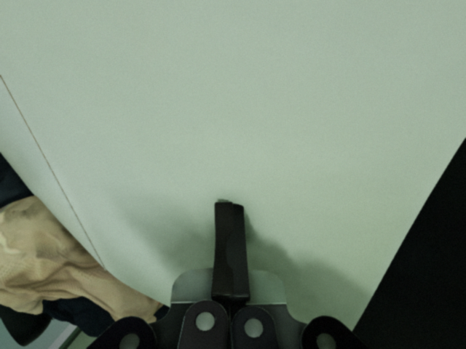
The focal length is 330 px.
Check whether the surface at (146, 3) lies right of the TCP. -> no
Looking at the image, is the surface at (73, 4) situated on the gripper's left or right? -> left
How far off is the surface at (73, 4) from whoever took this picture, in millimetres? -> 94
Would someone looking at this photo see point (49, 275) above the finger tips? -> no
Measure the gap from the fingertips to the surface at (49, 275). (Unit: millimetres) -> 266
